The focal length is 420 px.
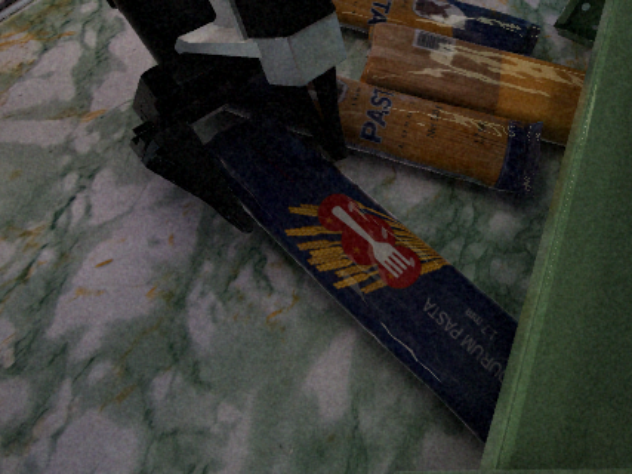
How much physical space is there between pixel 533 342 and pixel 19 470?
0.258m

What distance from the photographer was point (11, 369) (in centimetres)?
24.7

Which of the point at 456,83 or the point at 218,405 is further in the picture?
the point at 456,83

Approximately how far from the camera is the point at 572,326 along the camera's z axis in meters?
0.151

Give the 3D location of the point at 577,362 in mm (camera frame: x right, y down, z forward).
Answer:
(94, 45, 145)

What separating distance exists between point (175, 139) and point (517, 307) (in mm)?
249

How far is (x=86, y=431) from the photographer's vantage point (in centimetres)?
23.5

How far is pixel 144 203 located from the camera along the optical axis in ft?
1.004

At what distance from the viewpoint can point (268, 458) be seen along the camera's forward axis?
23.5 cm

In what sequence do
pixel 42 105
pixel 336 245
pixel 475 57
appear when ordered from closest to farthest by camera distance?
pixel 336 245 → pixel 42 105 → pixel 475 57

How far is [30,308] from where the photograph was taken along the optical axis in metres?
0.264

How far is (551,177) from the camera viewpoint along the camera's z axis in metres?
0.353

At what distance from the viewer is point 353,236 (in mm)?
262

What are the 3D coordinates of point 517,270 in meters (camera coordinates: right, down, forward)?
(0.151, 0.025, 0.306)

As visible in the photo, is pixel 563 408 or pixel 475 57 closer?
pixel 563 408

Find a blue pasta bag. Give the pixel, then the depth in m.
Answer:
[308, 222], 0.266 m

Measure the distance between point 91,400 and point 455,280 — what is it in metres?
0.223

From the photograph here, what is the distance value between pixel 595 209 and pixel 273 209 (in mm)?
177
